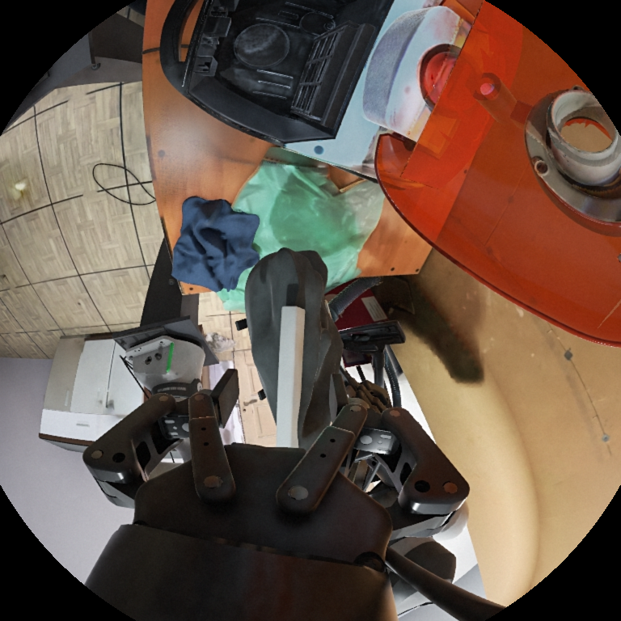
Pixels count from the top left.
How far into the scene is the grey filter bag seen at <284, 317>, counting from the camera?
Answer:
About 6.4 inches.
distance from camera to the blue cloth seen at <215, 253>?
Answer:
About 14.0 inches.
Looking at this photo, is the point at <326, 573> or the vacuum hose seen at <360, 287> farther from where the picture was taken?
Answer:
The vacuum hose seen at <360, 287>.
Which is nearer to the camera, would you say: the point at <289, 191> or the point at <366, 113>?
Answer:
The point at <366, 113>.
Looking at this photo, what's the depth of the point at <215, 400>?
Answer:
About 4.5 inches.
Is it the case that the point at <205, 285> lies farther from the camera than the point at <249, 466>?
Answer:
Yes.
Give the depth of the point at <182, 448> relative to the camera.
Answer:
About 16.4 inches.
